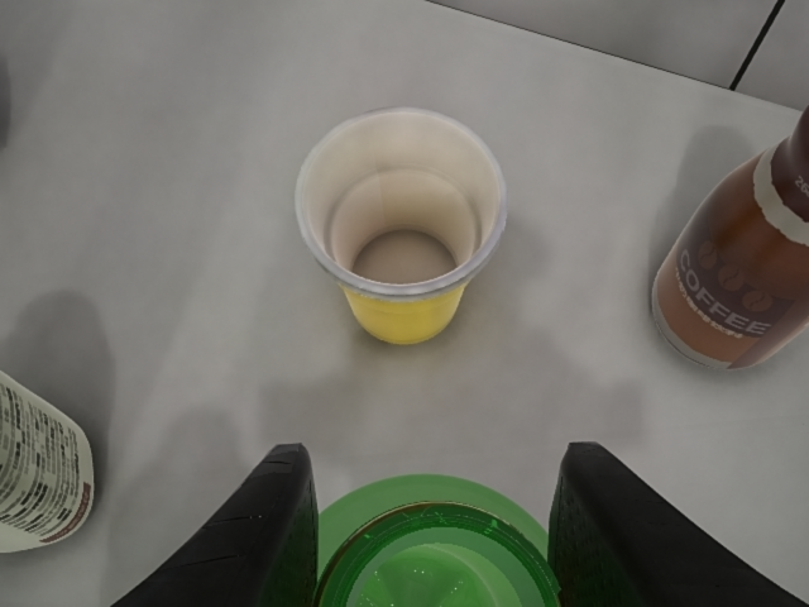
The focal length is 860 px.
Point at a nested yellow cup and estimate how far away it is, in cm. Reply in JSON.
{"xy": [378, 171], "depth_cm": 33.6}
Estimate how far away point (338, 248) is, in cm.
33.9
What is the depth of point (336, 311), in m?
0.377
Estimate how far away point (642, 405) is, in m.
0.360
